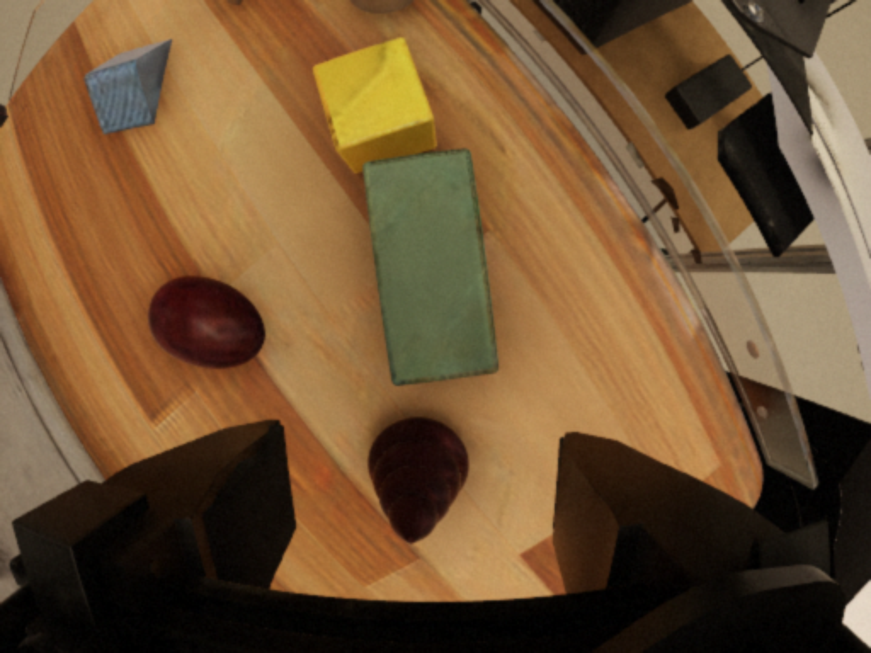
<question>How far do you have to raise or lower the gripper, in its own frame, to point straight at the blue triangular roof block at (121, 90)? Report lengths in inches.</question>
<answer>4.5 in up</answer>
<question>Estimate how far the dark red egg at (203, 332) sits to the left or right of the gripper tips. Report lengths in inches.</question>
<answer>2.9 in to the left</answer>
<question>Check the wrist cam and decide if the hand goes up or down to aim at the dark red egg at (203, 332).</question>
<answer>Up</answer>
<question>How far in the gripper's pointing direction does the blue triangular roof block at (121, 90) lie beyond the fingertips? Report lengths in inches.</question>
<answer>2.2 in</answer>
<question>is it lined up with the green arch block at (426, 242) within 0.83 in or not
True or false?</question>
<answer>False</answer>
